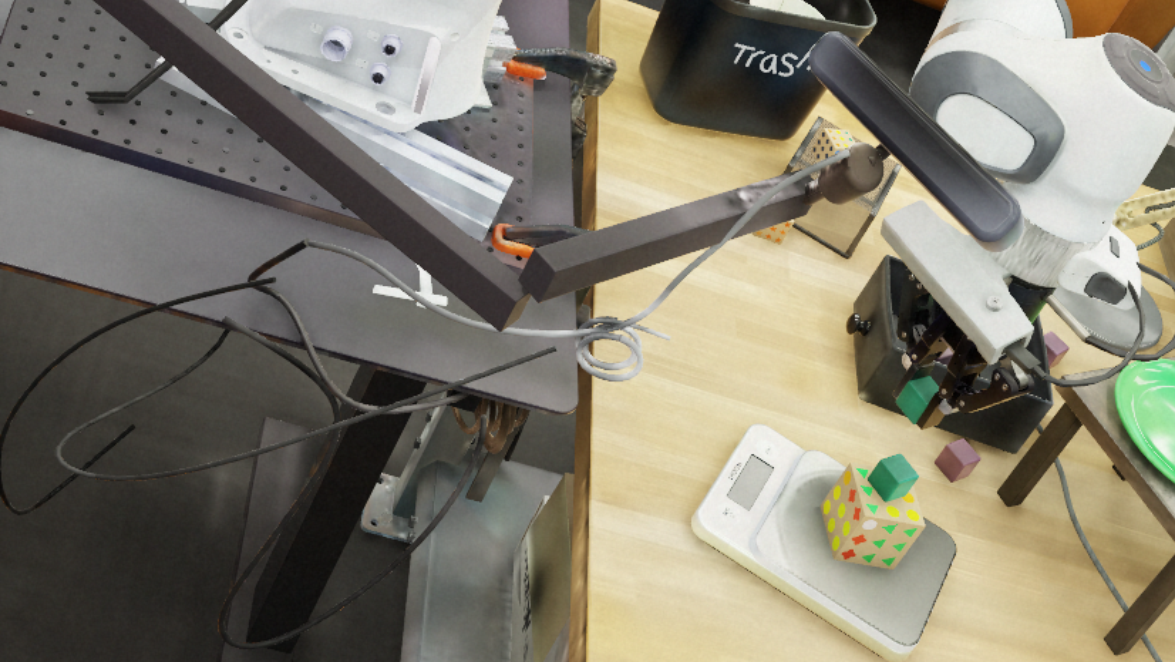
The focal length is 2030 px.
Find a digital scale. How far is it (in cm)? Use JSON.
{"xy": [788, 551], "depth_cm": 160.1}
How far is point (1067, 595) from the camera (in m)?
1.748
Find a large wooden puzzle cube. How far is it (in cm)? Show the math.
Pixel: (882, 544)
Endpoints: (829, 492), (910, 548)
Size in the image = sqrt((910 - 829)**2 + (548 - 492)**2) = 98 px
True size ~ 7.9 cm
Distance from the camera = focal length * true size / size in the image = 2030 * 7.9 / 98 = 163.6 cm
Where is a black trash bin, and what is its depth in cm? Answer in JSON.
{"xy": [761, 91], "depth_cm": 202.0}
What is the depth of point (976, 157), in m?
1.417
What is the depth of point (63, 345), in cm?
244.3
